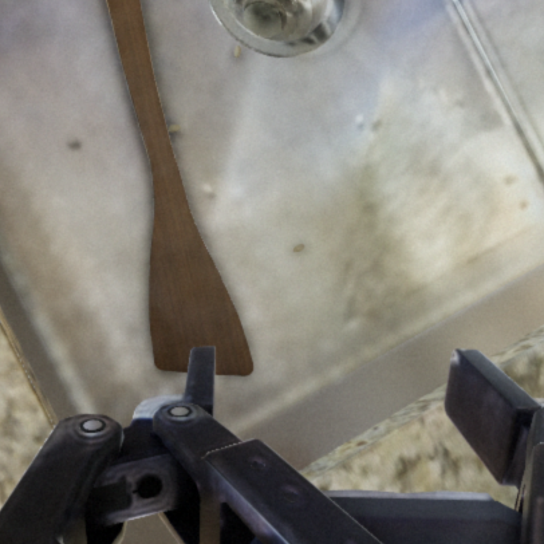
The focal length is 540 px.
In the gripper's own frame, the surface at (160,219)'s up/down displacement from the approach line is 0.7cm up.
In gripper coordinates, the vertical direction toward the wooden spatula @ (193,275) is down.
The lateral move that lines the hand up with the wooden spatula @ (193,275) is 5.3cm to the left.
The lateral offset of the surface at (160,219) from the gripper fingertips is 7.6cm to the left.
